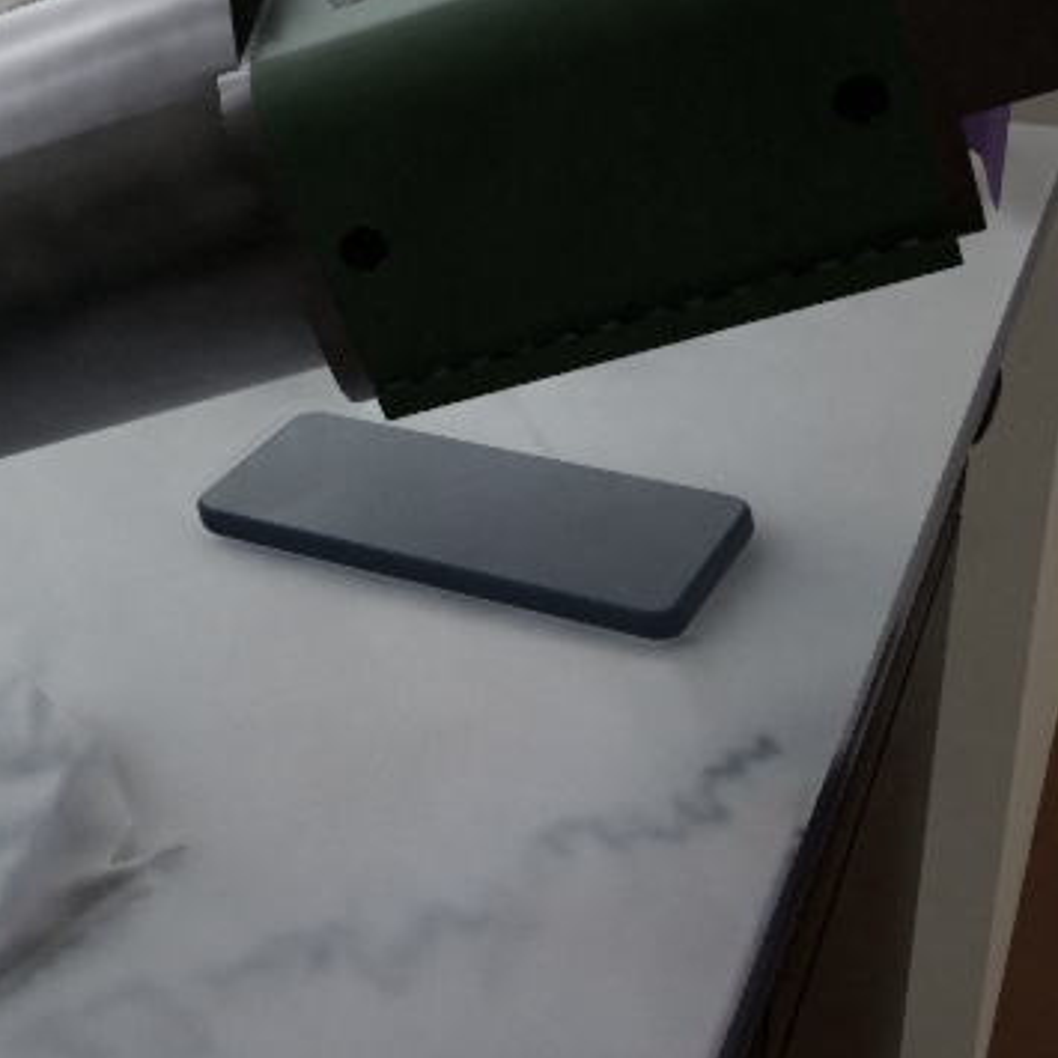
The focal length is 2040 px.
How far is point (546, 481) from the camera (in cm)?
68.3
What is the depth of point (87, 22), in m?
0.287
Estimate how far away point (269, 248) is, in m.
0.278
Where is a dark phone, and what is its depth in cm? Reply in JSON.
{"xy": [517, 552], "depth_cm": 64.2}
